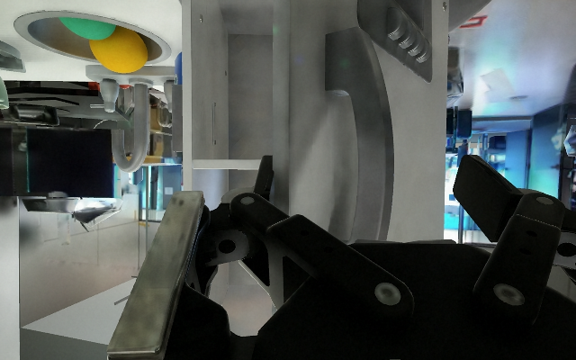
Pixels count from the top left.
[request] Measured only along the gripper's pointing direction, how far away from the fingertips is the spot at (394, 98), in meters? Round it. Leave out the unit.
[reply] 0.07
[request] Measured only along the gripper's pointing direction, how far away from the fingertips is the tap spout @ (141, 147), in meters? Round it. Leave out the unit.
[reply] 0.32
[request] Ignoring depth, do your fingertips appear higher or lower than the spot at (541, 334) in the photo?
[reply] higher
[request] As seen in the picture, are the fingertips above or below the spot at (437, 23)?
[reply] below
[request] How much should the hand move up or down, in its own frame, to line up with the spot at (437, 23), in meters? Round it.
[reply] up 0.05
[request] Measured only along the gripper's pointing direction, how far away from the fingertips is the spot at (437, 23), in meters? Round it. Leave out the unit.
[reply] 0.17
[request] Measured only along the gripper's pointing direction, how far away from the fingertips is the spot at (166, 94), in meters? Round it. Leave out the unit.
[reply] 0.36
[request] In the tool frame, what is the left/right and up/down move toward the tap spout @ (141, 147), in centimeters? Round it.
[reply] left 28 / down 14
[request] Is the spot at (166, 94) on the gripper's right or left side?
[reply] left
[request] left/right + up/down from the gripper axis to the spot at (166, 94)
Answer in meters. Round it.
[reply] left 0.24 / down 0.06
